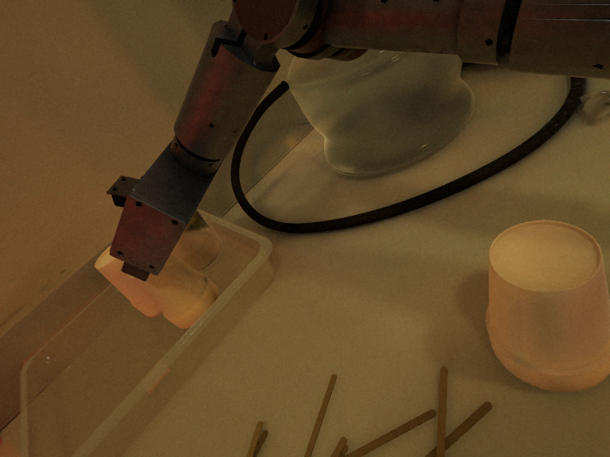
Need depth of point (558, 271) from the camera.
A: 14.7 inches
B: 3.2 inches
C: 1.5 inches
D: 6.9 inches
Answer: D
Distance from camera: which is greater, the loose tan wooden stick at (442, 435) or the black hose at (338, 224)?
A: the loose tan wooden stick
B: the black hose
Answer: B
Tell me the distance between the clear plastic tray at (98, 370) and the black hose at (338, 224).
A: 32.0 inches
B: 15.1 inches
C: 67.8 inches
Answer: B
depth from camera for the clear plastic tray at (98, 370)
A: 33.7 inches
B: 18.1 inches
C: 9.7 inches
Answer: B
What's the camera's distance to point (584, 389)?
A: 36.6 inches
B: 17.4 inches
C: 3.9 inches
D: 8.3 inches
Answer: D
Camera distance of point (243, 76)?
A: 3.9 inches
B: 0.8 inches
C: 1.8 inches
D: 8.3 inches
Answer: D
